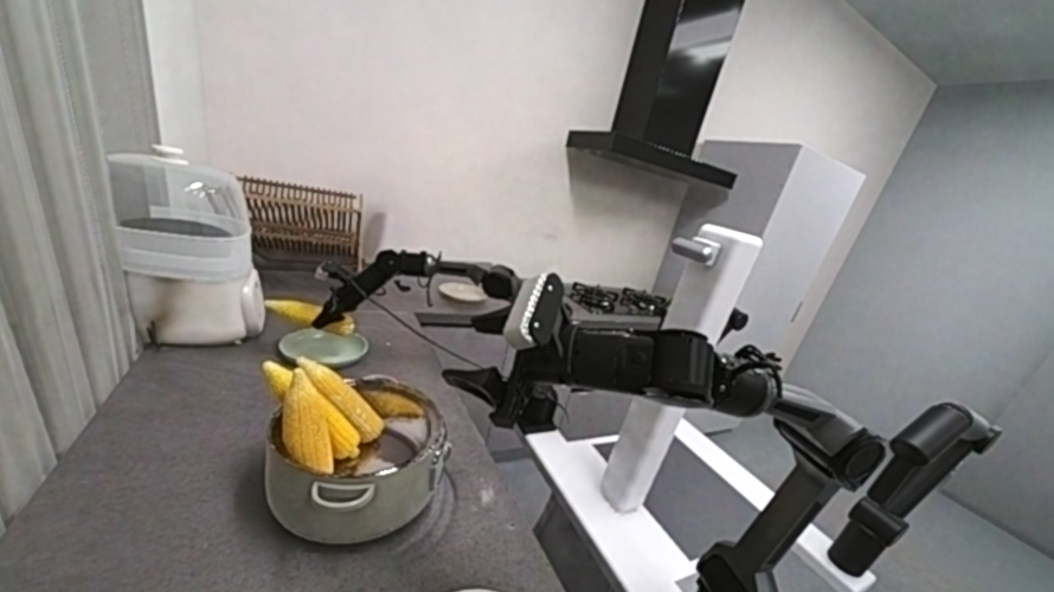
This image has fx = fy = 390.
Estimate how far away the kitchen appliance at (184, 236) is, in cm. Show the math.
Real size ≈ 41.9 cm
Opposite edges: (169, 146), (203, 344)
Size in the image = √((203 - 169)² + (344 - 146)²) = 201 px
Distance from the camera = focal length · real size / size in the image = 390 · 41.9 / 201 = 81.3 cm
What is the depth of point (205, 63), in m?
1.31
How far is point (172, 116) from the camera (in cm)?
102.6
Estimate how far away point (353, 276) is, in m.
0.92
